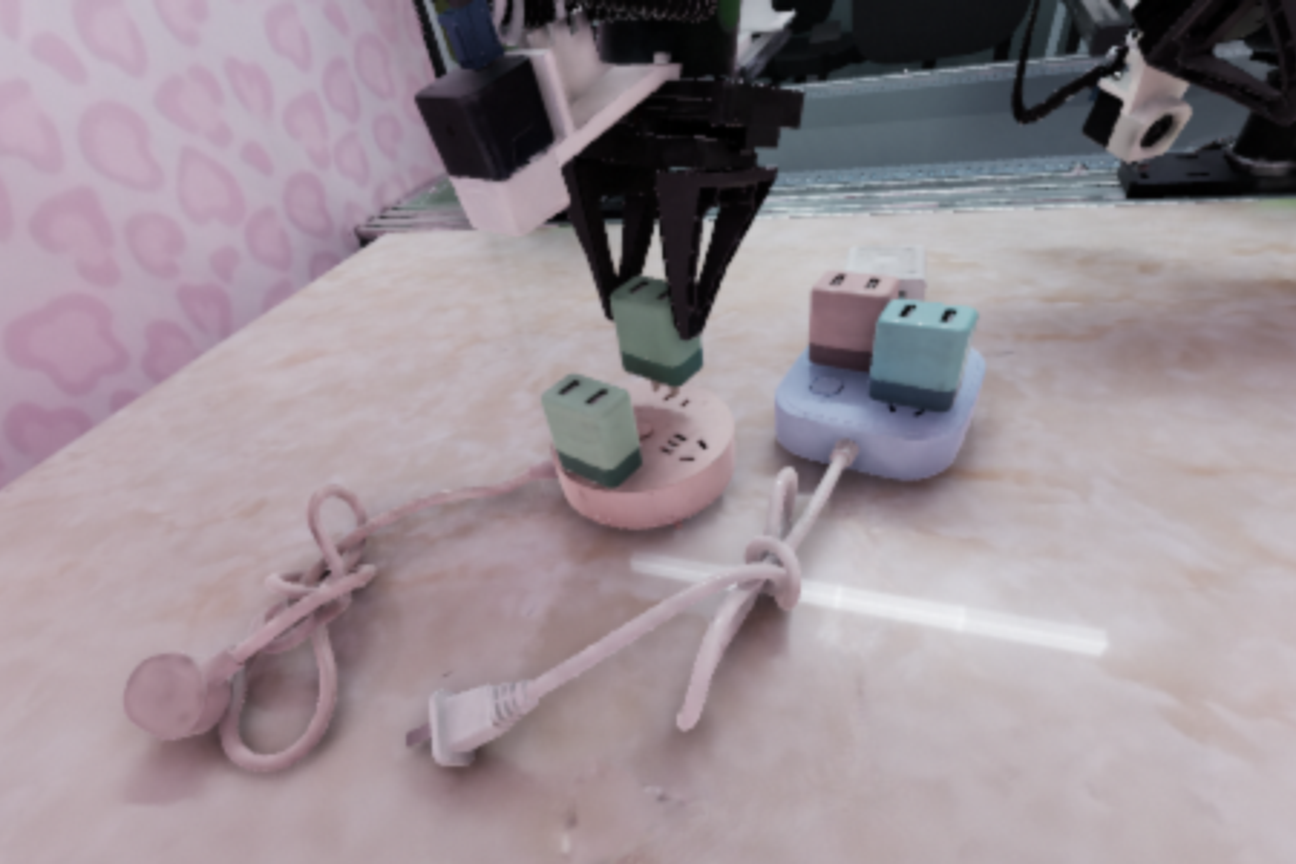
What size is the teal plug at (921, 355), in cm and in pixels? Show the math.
Physical size ≈ 5.0 cm
Edges: (914, 408), (930, 302)
Size in pixels = √((930 - 914)² + (408 - 302)²) = 107 px
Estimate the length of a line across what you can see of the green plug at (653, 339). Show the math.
Physical size ≈ 5.8 cm
Edges: (619, 286), (682, 383)
Size in pixels = √((682 - 619)² + (383 - 286)²) = 116 px
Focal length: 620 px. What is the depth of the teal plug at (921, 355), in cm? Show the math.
Depth = focal length · physical size / size in pixels = 620 · 5.0 / 107 = 29.0 cm
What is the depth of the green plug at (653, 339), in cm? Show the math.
Depth = focal length · physical size / size in pixels = 620 · 5.8 / 116 = 31.0 cm
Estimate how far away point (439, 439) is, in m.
0.421
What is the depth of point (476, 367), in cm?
48.5
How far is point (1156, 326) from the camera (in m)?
0.383
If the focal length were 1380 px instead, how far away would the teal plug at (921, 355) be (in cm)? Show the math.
Depth = focal length · physical size / size in pixels = 1380 · 5.0 / 107 = 64.5 cm
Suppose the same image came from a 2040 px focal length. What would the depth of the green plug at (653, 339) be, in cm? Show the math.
Depth = focal length · physical size / size in pixels = 2040 · 5.8 / 116 = 102.0 cm
